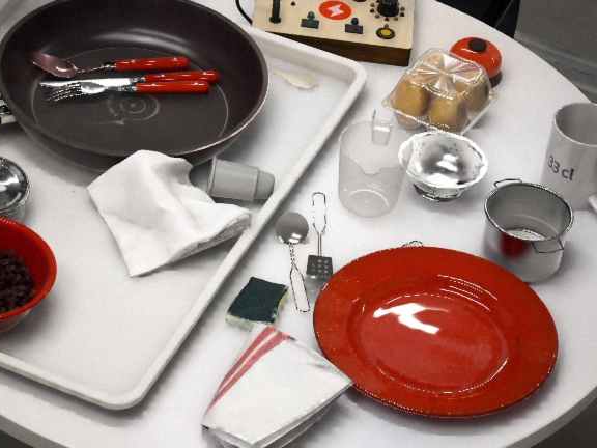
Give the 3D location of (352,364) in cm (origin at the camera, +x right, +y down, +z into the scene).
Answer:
(5.6, 14.4, 240.6)

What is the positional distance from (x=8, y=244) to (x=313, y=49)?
20.26 inches

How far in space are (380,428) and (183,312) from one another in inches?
9.85

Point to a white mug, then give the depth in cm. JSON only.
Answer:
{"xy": [569, 164], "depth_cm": 261.9}

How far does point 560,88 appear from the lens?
9.289 ft

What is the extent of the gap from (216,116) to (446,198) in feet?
0.935

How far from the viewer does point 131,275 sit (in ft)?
8.154

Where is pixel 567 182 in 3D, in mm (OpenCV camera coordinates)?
(302, -47, 2635)

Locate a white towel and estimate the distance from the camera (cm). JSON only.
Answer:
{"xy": [157, 216], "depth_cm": 251.2}

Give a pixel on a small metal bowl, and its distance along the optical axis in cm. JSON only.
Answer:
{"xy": [459, 176], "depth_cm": 266.7}

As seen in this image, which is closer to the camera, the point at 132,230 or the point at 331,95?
the point at 132,230

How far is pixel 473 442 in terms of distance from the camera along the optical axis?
236.4 centimetres

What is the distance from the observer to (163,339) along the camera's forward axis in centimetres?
242.2

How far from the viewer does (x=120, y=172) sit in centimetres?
254.1

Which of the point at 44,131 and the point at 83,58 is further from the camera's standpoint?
the point at 83,58

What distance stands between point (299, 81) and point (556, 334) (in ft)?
1.648

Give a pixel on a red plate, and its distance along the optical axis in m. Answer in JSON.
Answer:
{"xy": [459, 310], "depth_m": 2.507}

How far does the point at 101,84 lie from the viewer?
2.722 m

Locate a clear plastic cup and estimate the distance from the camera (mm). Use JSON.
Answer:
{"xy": [364, 150], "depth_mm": 2627}

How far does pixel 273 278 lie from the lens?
2.519m

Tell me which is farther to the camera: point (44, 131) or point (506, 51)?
point (506, 51)

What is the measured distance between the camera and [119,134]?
2662 mm
